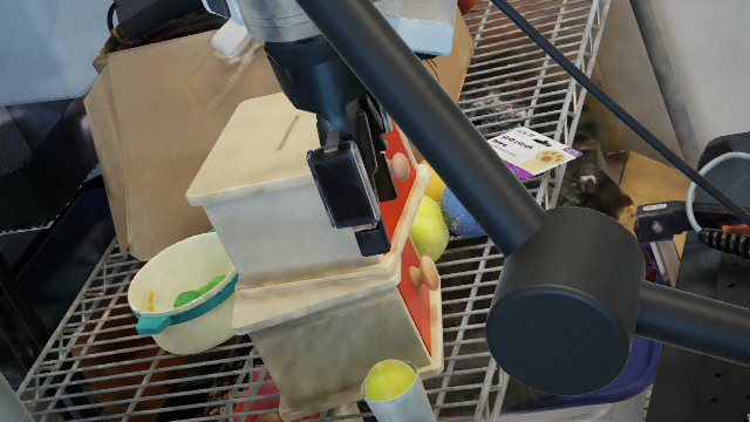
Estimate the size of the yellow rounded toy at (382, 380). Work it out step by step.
Actual span: about 3.8 cm
Edge pixels: (365, 380), (414, 380)
Span in pixels = 414 - 365 = 49 px
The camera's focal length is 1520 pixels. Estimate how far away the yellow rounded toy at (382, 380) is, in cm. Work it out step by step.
Distance from the camera = focal length * actual span / span in pixels = 1520 * 3.8 / 49 = 117.9 cm
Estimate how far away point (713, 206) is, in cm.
121.8
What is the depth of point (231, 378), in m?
2.010
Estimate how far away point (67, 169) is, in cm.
200.7
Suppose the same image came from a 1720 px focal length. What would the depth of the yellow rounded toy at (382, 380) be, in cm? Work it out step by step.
Distance from the camera = focal length * actual span / span in pixels = 1720 * 3.8 / 49 = 133.4 cm
